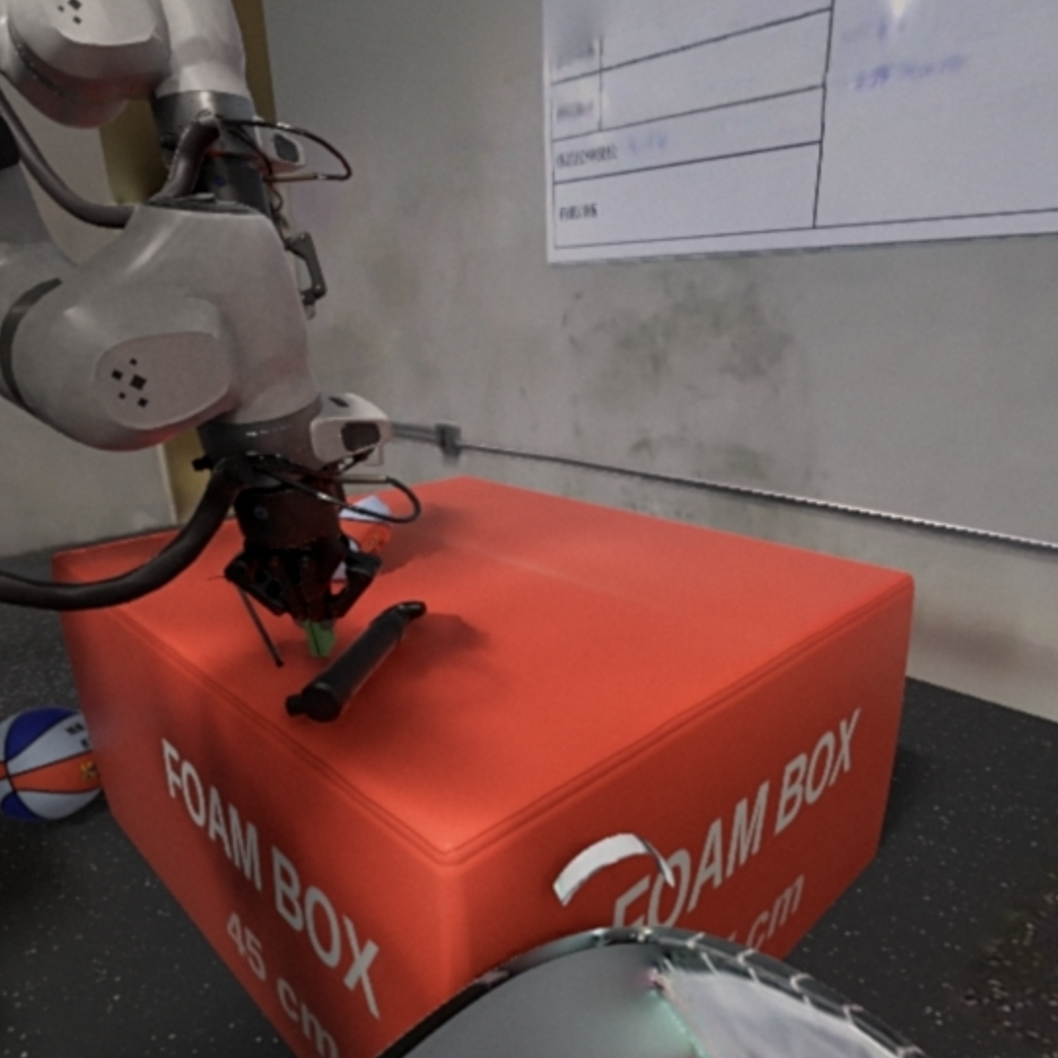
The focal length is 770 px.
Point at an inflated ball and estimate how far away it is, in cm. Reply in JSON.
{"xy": [44, 763], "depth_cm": 113.7}
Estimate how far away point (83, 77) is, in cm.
63.3
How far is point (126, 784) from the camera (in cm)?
106.7
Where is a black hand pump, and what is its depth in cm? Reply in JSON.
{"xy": [318, 702], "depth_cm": 62.3}
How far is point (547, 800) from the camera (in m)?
0.544
